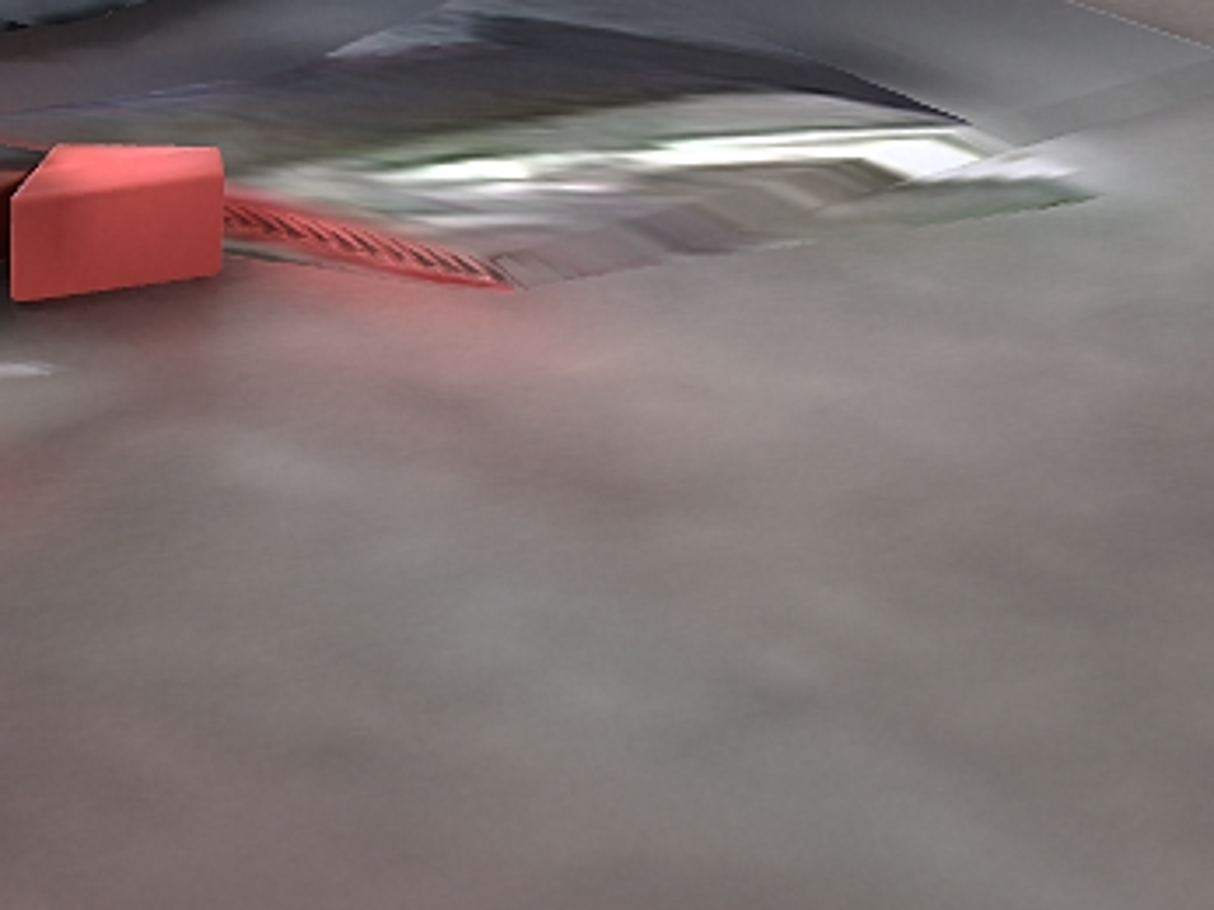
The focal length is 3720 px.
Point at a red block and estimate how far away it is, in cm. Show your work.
Pixel: (61, 215)
Edges: (10, 222), (223, 222)
Span in pixels = 223 - 10 = 213 px
Real span ≈ 3.2 cm
Distance from the camera = focal length × real span / span in pixels = 3720 × 3.2 / 213 = 55.9 cm
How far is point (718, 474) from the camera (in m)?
0.491
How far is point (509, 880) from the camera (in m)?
0.391
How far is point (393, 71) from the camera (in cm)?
62.8
